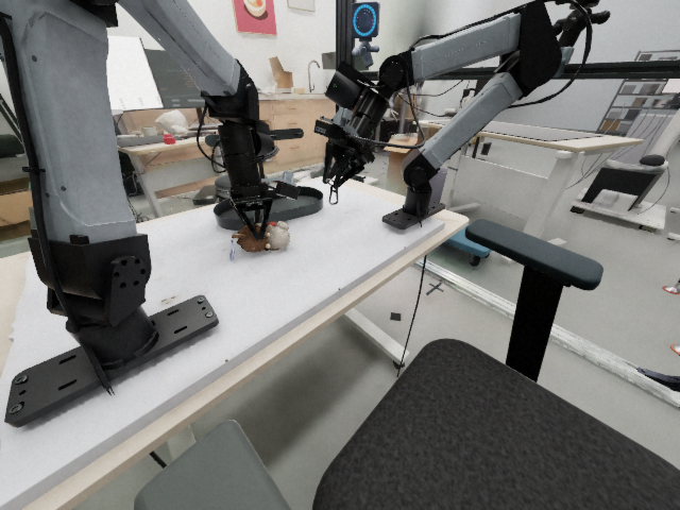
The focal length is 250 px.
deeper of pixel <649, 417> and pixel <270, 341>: pixel <649, 417>
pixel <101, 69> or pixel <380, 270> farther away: pixel <380, 270>
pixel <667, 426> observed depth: 82.2 cm
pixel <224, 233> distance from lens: 58.5 cm
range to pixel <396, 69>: 45.3 cm
